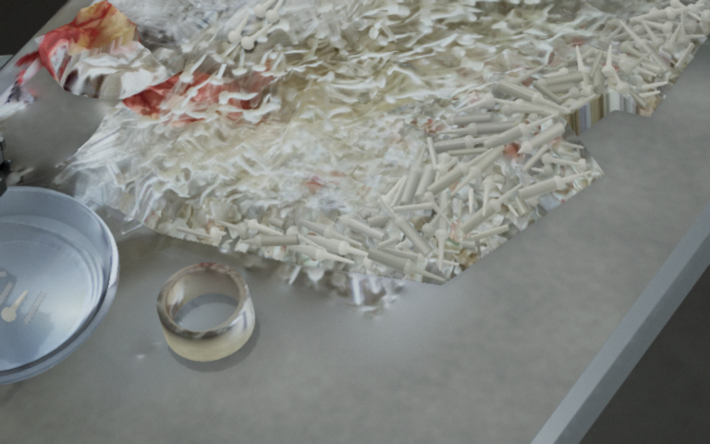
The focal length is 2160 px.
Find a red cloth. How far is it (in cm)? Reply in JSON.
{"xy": [182, 104], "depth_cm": 242.4}
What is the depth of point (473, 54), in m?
2.393
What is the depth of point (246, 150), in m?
2.344
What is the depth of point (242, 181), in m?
2.321
